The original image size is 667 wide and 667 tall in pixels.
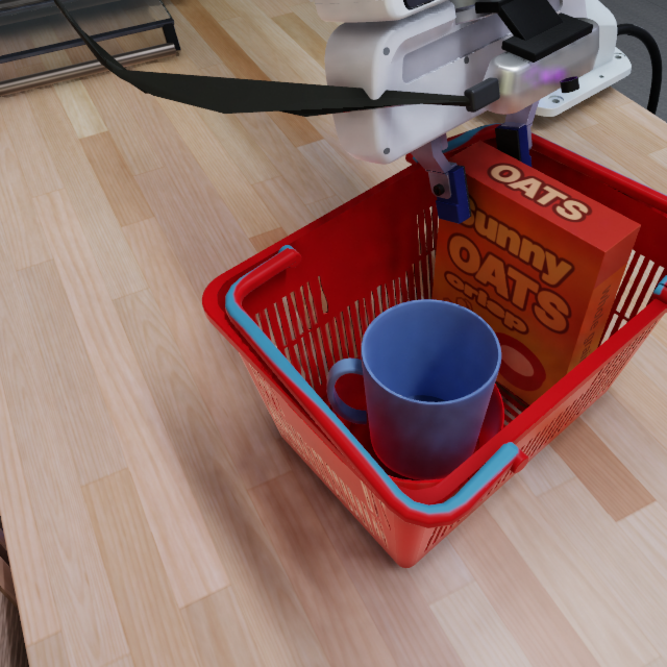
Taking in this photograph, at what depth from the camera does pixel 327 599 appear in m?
0.458

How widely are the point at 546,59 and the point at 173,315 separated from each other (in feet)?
1.250

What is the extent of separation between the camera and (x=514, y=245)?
0.470 meters

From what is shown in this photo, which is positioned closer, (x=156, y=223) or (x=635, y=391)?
(x=635, y=391)

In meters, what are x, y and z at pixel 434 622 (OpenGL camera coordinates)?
(0.063, -0.181, -0.445)

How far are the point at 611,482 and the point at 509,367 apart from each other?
0.109 meters

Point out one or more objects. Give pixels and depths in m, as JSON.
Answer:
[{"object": "blue mug", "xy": [427, 435], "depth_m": 0.452}, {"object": "red basket", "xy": [362, 264], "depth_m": 0.524}]

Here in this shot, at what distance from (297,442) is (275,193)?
13.28 inches

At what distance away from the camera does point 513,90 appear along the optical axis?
38.5 cm

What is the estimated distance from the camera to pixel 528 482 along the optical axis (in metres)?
0.508

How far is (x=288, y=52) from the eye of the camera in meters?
0.955

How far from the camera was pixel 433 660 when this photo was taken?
43.0 centimetres

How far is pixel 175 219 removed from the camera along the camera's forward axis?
2.383 ft

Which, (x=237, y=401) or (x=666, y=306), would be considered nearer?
(x=666, y=306)

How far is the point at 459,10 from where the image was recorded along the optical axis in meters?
0.405

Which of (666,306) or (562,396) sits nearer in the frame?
(562,396)

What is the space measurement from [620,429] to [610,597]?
0.132 metres

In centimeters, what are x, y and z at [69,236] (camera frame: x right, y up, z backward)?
(-26.6, 9.8, -71.6)
